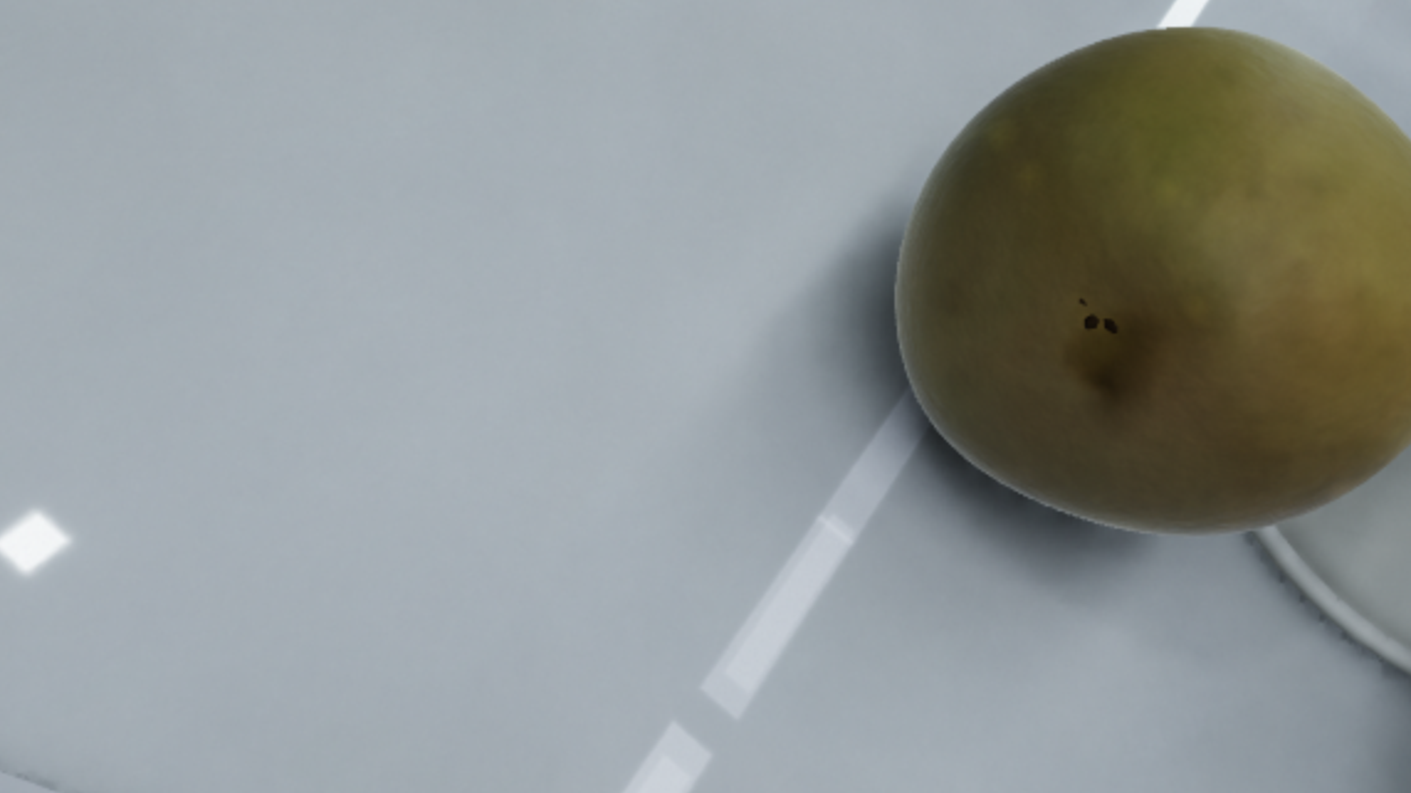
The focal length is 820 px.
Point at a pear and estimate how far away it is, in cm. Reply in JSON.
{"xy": [1115, 307], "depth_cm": 8.7}
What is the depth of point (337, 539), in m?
0.105
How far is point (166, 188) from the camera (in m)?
0.122
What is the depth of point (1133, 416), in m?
0.091
